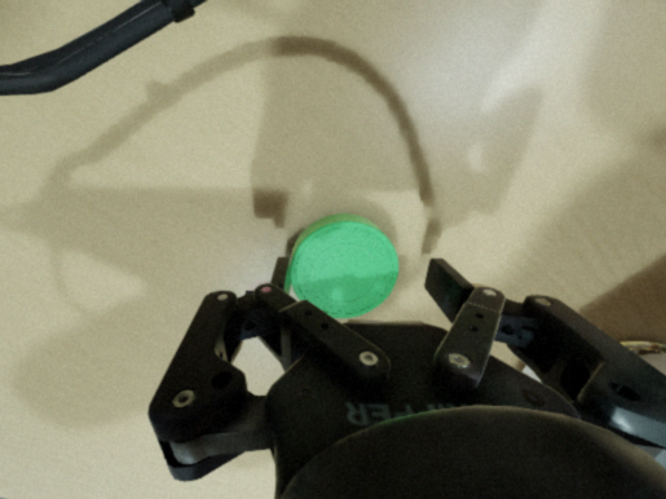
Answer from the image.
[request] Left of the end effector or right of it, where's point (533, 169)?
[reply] Right
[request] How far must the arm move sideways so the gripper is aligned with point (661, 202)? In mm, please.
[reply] 194 millimetres right
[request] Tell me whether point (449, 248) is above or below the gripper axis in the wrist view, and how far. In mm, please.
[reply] 7 millimetres up
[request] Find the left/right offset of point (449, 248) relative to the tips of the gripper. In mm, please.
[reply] 66 millimetres right
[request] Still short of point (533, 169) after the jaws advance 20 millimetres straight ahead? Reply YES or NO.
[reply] NO
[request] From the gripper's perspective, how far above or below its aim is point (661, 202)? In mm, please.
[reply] 39 millimetres up
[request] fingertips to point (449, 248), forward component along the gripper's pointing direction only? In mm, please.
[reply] Approx. 8 millimetres
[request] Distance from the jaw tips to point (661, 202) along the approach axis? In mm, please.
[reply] Approx. 11 millimetres
